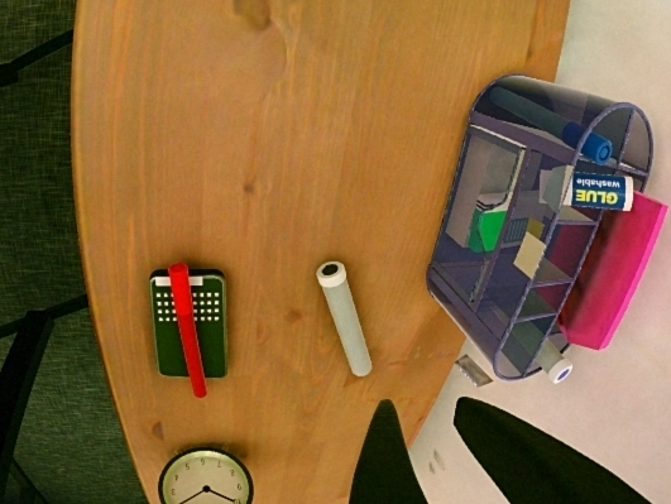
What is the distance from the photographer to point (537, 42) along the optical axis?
257 mm

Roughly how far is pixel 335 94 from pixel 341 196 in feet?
0.237

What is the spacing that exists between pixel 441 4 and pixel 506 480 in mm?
268

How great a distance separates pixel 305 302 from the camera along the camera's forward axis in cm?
31.2

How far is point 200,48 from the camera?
0.197m

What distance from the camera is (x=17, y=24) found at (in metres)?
0.605

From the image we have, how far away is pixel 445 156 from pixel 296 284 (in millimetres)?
150

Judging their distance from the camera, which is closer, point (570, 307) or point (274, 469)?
point (570, 307)

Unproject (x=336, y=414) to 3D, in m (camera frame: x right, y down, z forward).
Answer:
(0.002, 0.177, 0.404)

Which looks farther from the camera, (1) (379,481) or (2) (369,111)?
(2) (369,111)

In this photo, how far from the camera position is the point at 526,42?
255mm

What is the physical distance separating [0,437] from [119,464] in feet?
3.583

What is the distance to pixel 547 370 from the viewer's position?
273mm

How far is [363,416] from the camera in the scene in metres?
0.421

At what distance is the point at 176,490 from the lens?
32.1 cm

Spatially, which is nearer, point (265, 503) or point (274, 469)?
point (274, 469)

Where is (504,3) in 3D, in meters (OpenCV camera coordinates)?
(0.128, -0.183, 0.234)
